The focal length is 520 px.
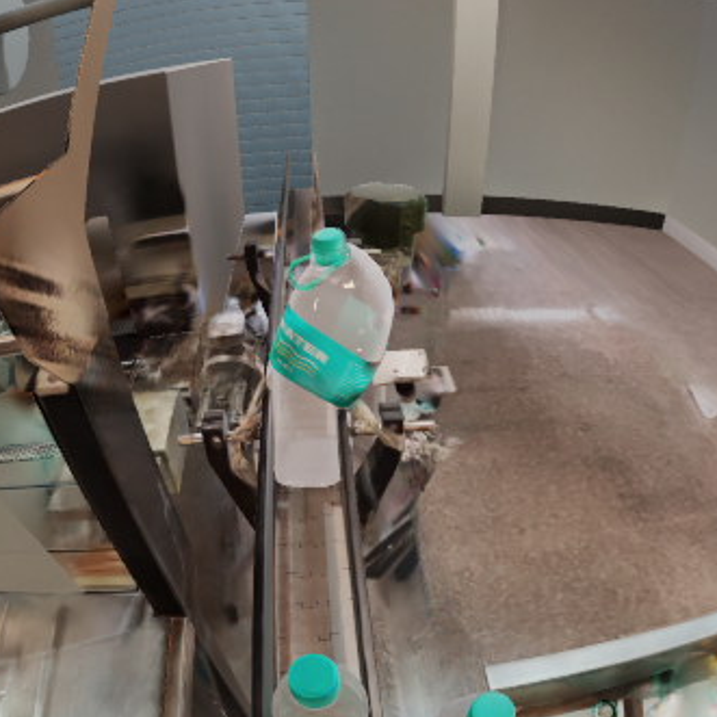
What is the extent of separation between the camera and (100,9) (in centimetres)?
44.7

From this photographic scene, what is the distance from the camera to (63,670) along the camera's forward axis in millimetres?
535

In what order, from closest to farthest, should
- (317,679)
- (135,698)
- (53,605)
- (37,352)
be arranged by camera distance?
(317,679) < (37,352) < (135,698) < (53,605)

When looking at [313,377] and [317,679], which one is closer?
[317,679]

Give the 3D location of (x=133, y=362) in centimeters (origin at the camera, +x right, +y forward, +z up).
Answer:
(-51.3, 111.8, 0.2)

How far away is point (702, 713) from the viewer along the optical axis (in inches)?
15.87

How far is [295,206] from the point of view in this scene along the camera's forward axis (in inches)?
60.69

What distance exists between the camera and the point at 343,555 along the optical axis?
0.559 metres

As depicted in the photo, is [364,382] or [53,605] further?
[53,605]

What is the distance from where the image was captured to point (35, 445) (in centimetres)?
89.3

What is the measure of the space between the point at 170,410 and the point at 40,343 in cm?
63.1

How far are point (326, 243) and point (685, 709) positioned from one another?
0.660m

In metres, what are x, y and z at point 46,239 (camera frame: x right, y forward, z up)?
(-0.251, 0.367, 0.106)

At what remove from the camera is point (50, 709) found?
0.484 m

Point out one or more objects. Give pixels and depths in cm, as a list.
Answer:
- large bottle (321, 339): 56.4 cm

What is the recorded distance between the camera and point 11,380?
825 mm

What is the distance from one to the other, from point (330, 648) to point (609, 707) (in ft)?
1.053

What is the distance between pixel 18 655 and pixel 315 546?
0.480 m
